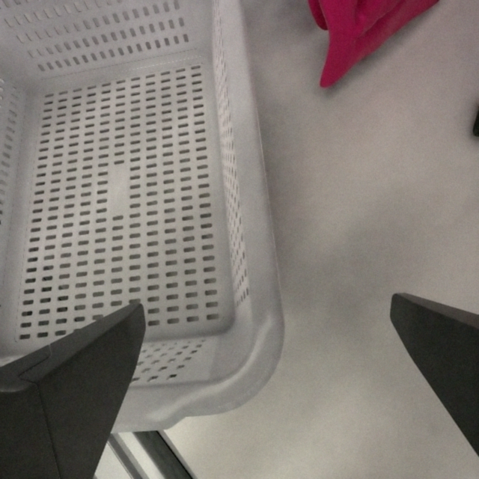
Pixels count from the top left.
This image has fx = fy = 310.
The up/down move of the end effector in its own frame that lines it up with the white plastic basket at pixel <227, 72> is 100 millimeters up.
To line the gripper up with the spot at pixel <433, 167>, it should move 159 millimeters to the right and 42 millimeters up.
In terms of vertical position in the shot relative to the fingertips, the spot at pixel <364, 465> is further down.
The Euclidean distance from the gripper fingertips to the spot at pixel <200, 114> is 257 millimeters.
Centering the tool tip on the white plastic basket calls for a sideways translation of 15 millimeters to the left.
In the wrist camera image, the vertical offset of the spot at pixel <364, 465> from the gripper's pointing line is 153 millimeters down.
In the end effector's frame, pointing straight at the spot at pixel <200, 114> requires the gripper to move up.
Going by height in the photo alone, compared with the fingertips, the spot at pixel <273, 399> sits lower.
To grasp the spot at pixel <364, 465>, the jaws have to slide right.
